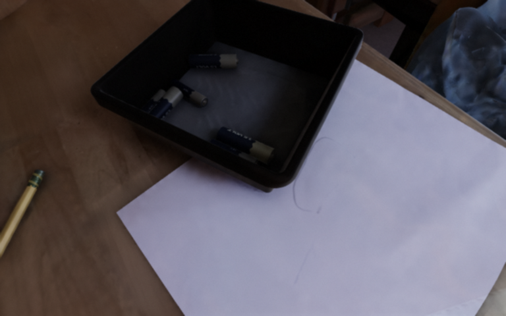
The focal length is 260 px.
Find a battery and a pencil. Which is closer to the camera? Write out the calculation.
Battery: pixel (219, 64), depth ≈ 26.4 cm
Pencil: pixel (16, 212), depth ≈ 19.1 cm
Comparison: 19.1 < 26.4
Closer: pencil
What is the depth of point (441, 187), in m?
0.205
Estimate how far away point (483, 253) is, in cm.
18.1
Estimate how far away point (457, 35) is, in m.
0.293
